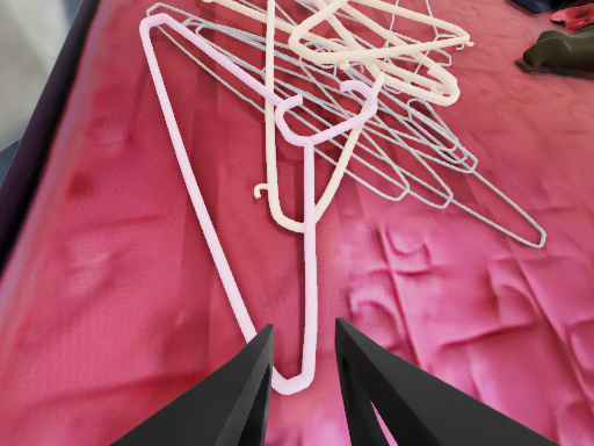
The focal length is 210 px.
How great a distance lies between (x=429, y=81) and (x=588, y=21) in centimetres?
50.0

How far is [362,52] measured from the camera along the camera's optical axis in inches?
8.87

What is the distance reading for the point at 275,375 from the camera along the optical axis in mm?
144

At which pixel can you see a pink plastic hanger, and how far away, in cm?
[203, 217], 17.6 cm

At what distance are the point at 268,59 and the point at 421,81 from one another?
0.189m

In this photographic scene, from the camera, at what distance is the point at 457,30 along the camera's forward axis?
14.64 inches

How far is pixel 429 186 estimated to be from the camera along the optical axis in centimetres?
23.4

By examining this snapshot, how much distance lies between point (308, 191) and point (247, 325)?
4.51 inches

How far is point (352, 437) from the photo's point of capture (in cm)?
6.7

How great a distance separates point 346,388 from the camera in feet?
0.240

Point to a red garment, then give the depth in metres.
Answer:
[573, 22], 0.439 metres

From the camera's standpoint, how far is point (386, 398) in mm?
44

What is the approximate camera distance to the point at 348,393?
7.2cm

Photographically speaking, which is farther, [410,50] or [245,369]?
[410,50]

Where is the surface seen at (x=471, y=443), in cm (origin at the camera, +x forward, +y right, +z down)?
(2.9, 2.4, 3.0)

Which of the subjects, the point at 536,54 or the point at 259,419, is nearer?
the point at 259,419

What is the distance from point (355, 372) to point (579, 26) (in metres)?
0.807

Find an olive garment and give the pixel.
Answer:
(580,54)

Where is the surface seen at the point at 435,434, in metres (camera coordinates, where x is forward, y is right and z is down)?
(0.030, 0.020, 0.030)

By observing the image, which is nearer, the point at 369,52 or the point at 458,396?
the point at 458,396

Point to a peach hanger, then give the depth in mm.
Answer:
[405,49], 264 mm
